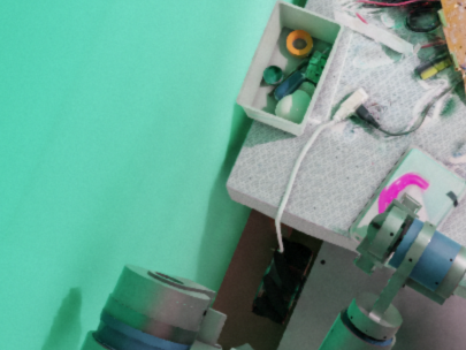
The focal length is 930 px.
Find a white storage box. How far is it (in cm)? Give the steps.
Location: (250, 88)
Edge pixels: (266, 124), (311, 11)
Span in the image = sqrt((311 - 266)^2 + (124 - 11)^2) = 122 px
True span ≈ 17.9 cm
Distance = focal length * true span / span in the image = 930 * 17.9 / 122 = 136.5 cm
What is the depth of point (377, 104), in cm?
143.7
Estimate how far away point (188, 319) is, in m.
0.829
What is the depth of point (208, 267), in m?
1.794
